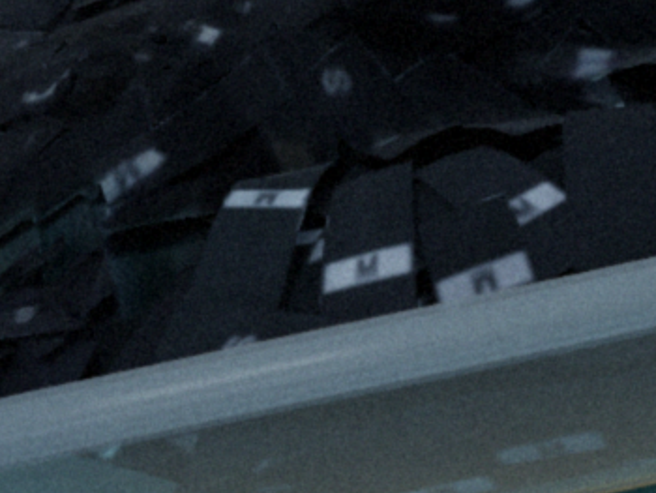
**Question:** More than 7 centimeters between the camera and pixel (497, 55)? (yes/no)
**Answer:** yes

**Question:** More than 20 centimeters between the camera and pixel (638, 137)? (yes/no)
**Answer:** no

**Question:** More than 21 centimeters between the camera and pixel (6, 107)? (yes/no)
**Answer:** no

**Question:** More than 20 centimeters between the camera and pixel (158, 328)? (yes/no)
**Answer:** no

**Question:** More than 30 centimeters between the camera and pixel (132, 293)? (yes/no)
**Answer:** no

